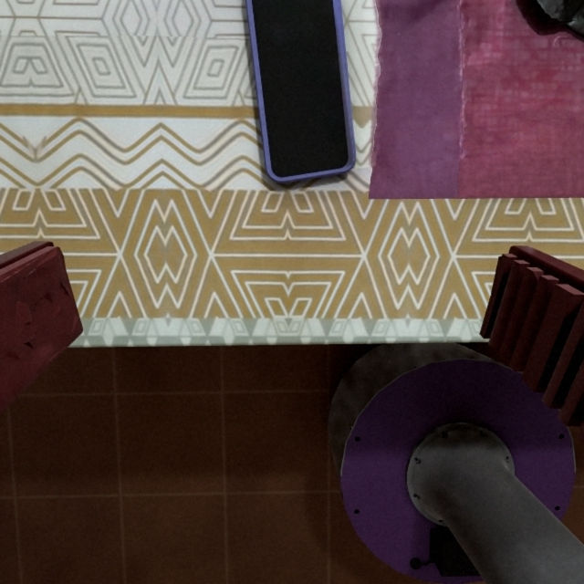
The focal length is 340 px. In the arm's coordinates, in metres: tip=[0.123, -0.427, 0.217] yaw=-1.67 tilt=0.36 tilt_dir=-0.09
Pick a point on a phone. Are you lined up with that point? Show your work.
Phone: at (302, 99)
Where the gripper would land: (286, 272)
Error right in the picture: about 0.013 m
Error up in the picture: about 0.144 m
Picture right, in the arm's axes = (cos(yaw), sin(yaw)) = (cos(-1.67), sin(-1.67)) = (-0.099, -0.995)
Picture up, in the arm's axes = (-sin(yaw), cos(yaw)) = (0.995, -0.099)
Move = error right * picture right + error up * picture up = 0.013 * (-0.099, -0.995) + 0.144 * (0.995, -0.099) = (0.142, -0.027) m
Target = tip + move = (0.123, -0.427) + (0.142, -0.027) = (0.265, -0.454) m
Length of the move = sqrt(0.142^2 + (-0.027)^2) = 0.145 m
Lined up (within 0.02 m)? 0.145 >= 0.02, so no
